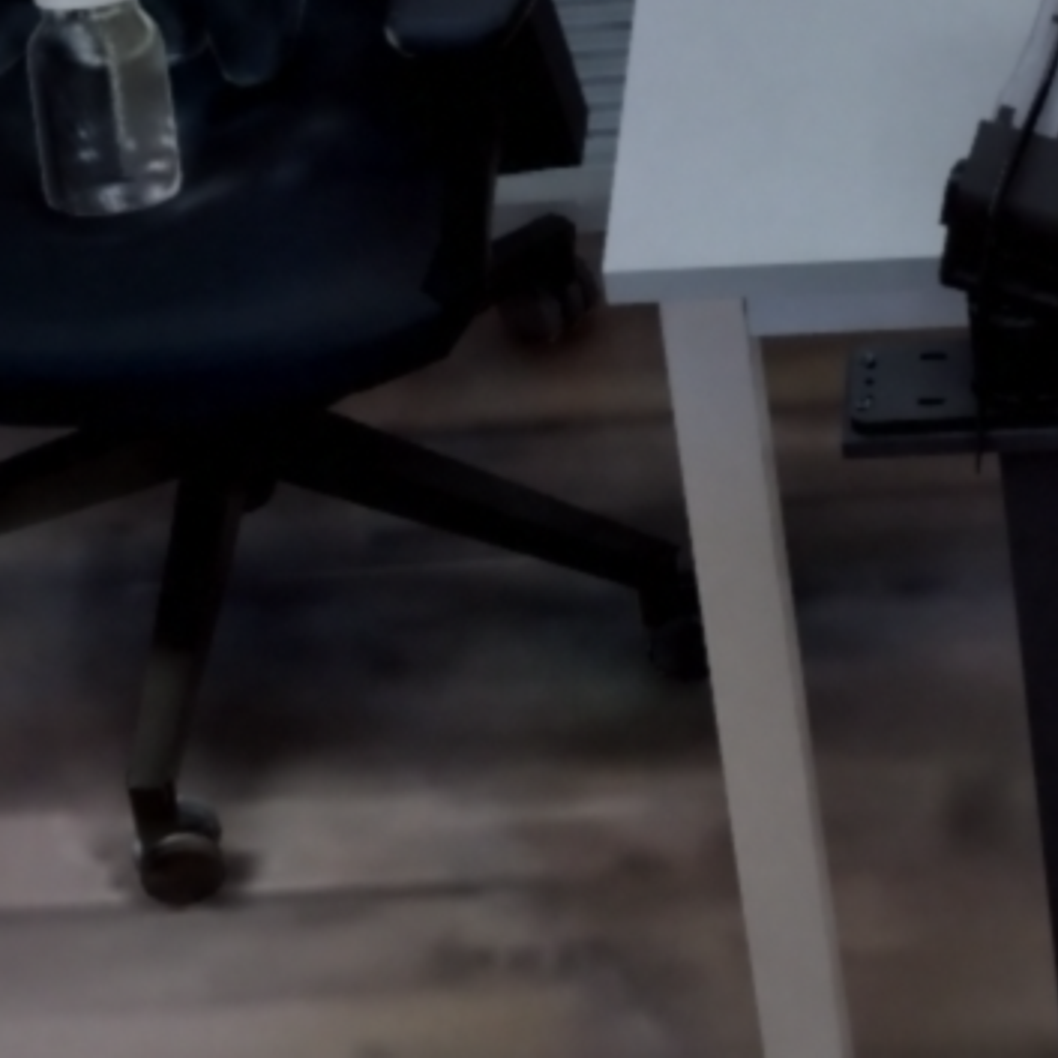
- the clear bottle located at (79, 76) longest visible dimension (m): 0.13
- width (the clear bottle located at (79, 76)) (m): 0.09
- the clear bottle located at (79, 76) camera depth (m): 4.99
